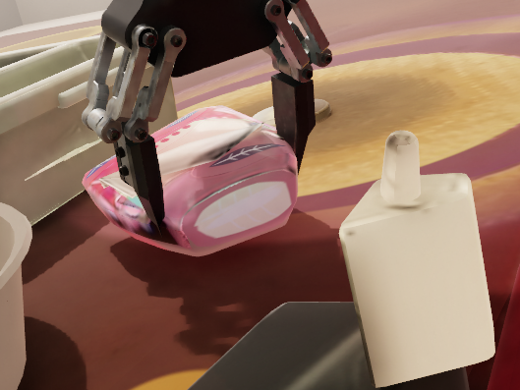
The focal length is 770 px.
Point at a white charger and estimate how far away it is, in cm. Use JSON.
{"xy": [408, 328], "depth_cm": 19.3}
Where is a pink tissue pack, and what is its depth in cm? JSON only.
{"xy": [244, 189], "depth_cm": 37.2}
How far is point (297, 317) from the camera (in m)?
0.247
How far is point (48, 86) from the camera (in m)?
0.510
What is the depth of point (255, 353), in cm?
23.3
